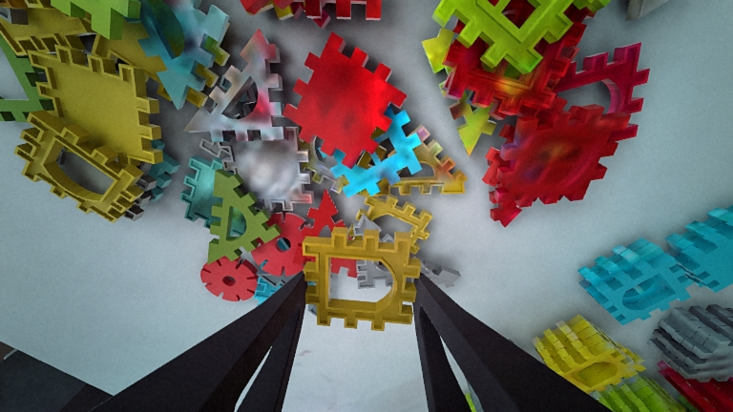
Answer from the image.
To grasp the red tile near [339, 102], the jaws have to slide left.
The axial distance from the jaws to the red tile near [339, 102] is 1.8 in.
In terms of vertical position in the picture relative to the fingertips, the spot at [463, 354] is further down.
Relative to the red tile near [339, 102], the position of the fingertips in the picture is lower.
